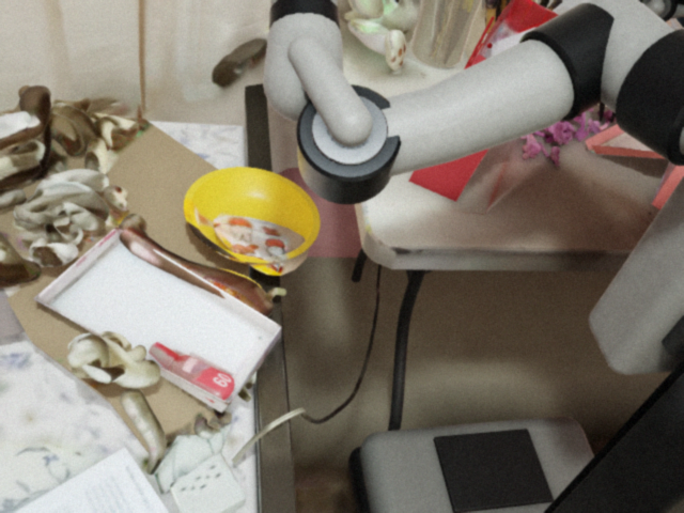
### Estimate depth: the yellow bowl filling near (264, 238).
A: 53.4 centimetres
B: 27.5 centimetres
C: 103.9 centimetres
D: 14.1 centimetres
C

### Measure the yellow bowl filling near (264, 238) to the white tray near (236, 340), straight line.
A: 1.6 centimetres
B: 15.8 centimetres
C: 7.3 centimetres
D: 3.4 centimetres
B

### Looking at this photo, what's the depth of the point at (105, 172)?
A: 25.4 centimetres
B: 110.9 centimetres
C: 12.1 centimetres
D: 53.1 centimetres
B

### Can you tell me whether the translucent container near (452, 17) or the point at (73, 336) is closer to the camera?
A: the translucent container near (452, 17)
B: the point at (73, 336)
B

